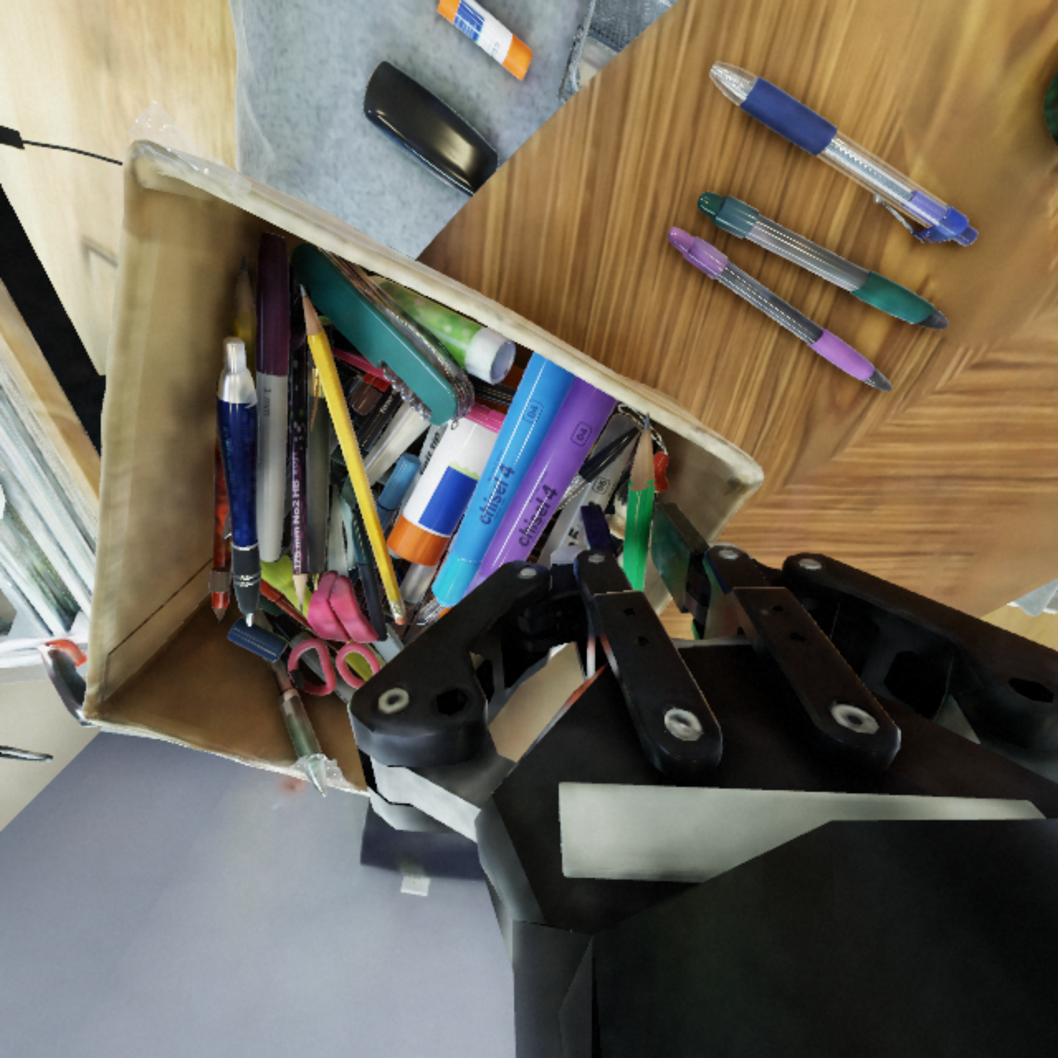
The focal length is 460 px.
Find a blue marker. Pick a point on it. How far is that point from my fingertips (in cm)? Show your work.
Where the fingertips would meet: at (626, 529), depth ≈ 16.6 cm
Blue marker: at (523, 427), depth ≈ 17.7 cm
Ahead = object depth - fingertip depth = 17.7 - 16.6 = 1.1 cm
Right of the fingertips ≈ -3.7 cm
Down from the fingertips ≈ -3.9 cm
Straight-line distance = √(ahead² + right² + down²) = √(1.1² + (-3.7)² + (-3.9)²) = 5.5 cm
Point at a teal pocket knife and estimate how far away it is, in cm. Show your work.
Location: (443, 389)
Edges: (302, 243), (464, 416)
Apparent size = √((464 - 302)² + (416 - 243)²) = 237 px
Real size ≈ 9.0 cm
Distance = focal length × real size / apparent size = 460 × 9.0 / 237 = 17.5 cm
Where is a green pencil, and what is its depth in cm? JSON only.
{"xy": [632, 556], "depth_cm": 16.3}
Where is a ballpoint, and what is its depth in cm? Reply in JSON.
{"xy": [233, 417], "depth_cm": 17.5}
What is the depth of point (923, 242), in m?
0.209
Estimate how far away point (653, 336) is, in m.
0.231
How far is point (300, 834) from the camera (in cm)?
148.5
